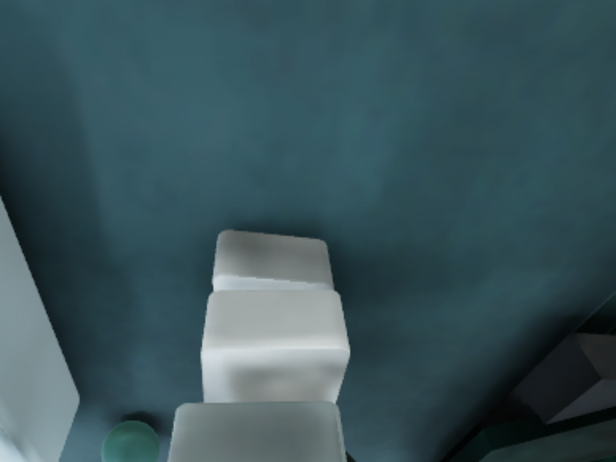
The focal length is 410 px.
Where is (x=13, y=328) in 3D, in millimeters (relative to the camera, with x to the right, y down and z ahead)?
(-99, 33, 126)

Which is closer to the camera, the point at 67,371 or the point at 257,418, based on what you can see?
the point at 257,418

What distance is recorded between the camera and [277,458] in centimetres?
8.5

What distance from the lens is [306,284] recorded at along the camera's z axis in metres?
0.12

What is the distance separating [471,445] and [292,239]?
0.13 meters

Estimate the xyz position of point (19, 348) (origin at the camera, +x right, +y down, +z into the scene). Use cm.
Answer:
(-10.0, 4.1, 13.1)

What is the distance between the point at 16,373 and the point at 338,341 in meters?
0.11

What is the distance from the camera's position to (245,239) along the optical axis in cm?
13.1

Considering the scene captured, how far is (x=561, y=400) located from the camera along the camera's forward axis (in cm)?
16.5

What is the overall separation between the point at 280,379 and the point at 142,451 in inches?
5.25

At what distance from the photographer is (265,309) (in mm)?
115

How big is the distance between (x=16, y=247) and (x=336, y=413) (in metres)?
0.11

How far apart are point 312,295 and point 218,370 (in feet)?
0.11

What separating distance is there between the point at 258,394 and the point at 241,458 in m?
0.03

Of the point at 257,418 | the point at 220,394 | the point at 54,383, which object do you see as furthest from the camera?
the point at 54,383

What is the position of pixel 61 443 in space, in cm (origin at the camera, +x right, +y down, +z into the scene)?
(-11.3, 9.7, 17.2)

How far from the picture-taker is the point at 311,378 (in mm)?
114

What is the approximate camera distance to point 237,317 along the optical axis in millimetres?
112

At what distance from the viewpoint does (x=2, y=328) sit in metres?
0.12

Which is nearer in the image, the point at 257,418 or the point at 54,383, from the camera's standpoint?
the point at 257,418

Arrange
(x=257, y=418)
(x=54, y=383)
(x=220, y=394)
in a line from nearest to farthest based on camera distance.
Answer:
(x=257, y=418) → (x=220, y=394) → (x=54, y=383)

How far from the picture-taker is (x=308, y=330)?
0.363ft

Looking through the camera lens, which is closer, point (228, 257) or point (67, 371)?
point (228, 257)
